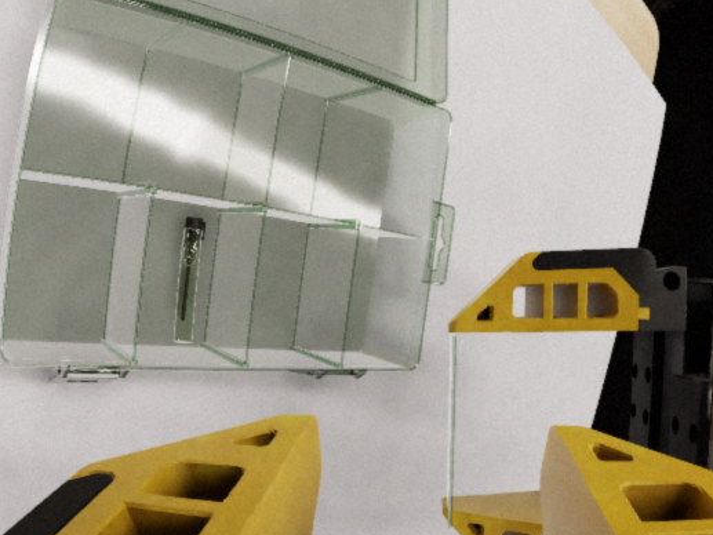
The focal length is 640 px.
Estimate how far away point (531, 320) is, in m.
0.20
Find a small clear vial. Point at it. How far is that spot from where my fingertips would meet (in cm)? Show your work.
Where the fingertips would meet: at (429, 445), depth ≈ 10.0 cm
Small clear vial: at (192, 265), depth ≈ 25.1 cm
Ahead = object depth - fingertip depth = 25.1 - 10.0 = 15.1 cm
Right of the fingertips ≈ -9.2 cm
Down from the fingertips ≈ -4.8 cm
Straight-line distance = sqrt(ahead^2 + right^2 + down^2) = sqrt(15.1^2 + (-9.2)^2 + (-4.8)^2) = 18.3 cm
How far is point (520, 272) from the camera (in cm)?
19.8
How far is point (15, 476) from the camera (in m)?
0.22
